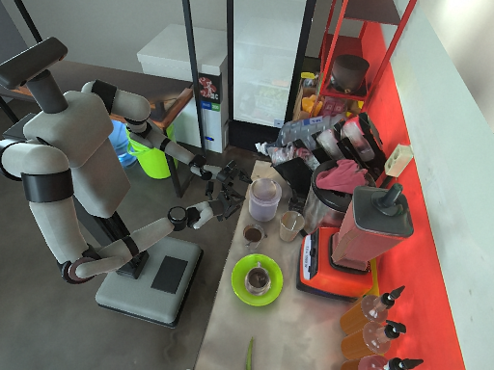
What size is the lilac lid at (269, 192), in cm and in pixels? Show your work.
True span: about 12.7 cm
Edges: (248, 192), (281, 192)
Span in pixels = 281 - 248 = 33 px
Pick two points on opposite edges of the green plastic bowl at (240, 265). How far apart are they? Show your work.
True span: about 17.5 cm
Edges: (257, 254), (257, 306)
Span in pixels = 306 - 254 = 52 px
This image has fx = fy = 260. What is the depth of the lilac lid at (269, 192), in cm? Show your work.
Depth = focal length * true span / span in pixels = 260 * 12.7 / 33 = 100.1 cm
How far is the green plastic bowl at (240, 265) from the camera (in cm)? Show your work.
Depth = focal length * true span / span in pixels = 260 * 17.5 / 52 = 87.5 cm
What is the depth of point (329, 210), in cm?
88.5
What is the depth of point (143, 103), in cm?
83.1
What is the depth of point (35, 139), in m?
0.633
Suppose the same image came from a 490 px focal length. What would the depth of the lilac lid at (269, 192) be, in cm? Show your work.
Depth = focal length * true span / span in pixels = 490 * 12.7 / 33 = 188.6 cm
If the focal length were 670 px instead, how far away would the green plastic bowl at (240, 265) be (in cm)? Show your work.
Depth = focal length * true span / span in pixels = 670 * 17.5 / 52 = 225.5 cm
